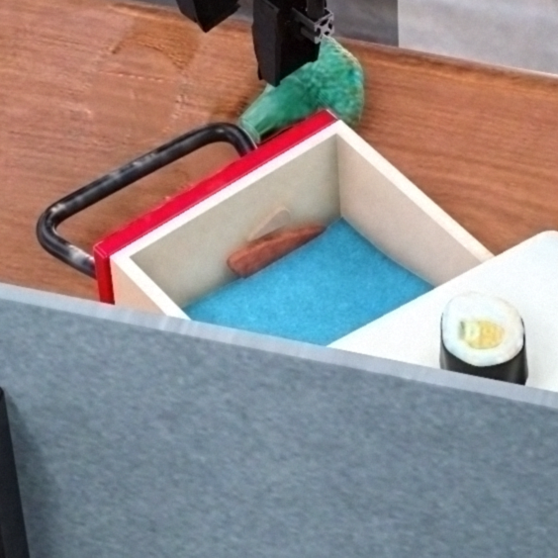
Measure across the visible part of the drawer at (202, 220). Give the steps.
Actual span ~ 15.8 cm
Endpoints: (38, 242), (422, 192)
Apparent span = sqrt((422 - 38)**2 + (242 - 192)**2) = 387 px
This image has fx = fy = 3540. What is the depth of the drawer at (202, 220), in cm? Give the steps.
Depth = focal length * actual span / apparent span = 3540 * 15.8 / 387 = 144.5 cm
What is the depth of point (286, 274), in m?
1.380
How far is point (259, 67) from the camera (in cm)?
142.2
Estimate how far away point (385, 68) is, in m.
1.510
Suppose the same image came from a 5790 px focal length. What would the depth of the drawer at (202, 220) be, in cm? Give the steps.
Depth = focal length * actual span / apparent span = 5790 * 15.8 / 387 = 236.4 cm
